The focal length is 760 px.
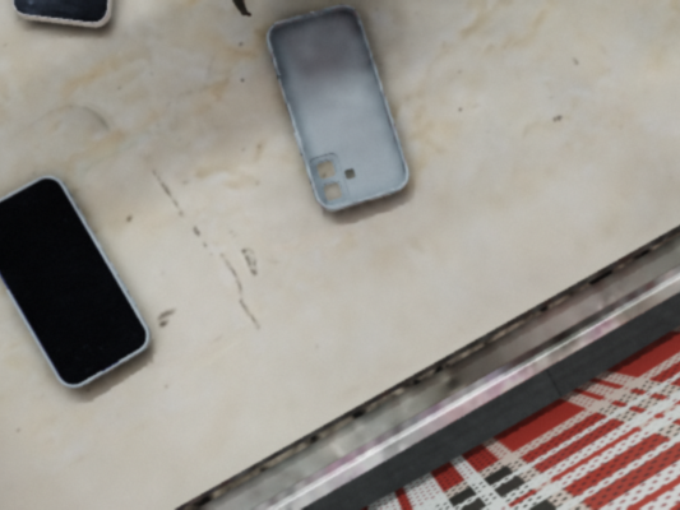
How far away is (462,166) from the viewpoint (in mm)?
592

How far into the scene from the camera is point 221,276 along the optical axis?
581 millimetres

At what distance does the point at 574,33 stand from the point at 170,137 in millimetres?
327

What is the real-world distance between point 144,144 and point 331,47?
0.161 meters

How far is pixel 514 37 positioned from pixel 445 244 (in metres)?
0.172

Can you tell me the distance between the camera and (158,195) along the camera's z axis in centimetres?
58.1

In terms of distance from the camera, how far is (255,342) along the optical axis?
58.0 cm

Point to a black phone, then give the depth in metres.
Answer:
[33, 218], 0.565 metres

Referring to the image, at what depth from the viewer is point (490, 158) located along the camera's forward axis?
59.3 cm

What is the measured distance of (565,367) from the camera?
1356 mm

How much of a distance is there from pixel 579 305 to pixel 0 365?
44.9 cm

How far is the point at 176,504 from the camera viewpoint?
57.3cm

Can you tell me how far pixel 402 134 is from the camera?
1.938 ft

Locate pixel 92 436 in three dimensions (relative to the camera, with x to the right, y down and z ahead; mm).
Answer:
(-185, 136, 572)

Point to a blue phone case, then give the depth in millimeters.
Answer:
(331, 91), 586 millimeters

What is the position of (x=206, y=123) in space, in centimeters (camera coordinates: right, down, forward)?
(-10.3, -10.1, 58.4)
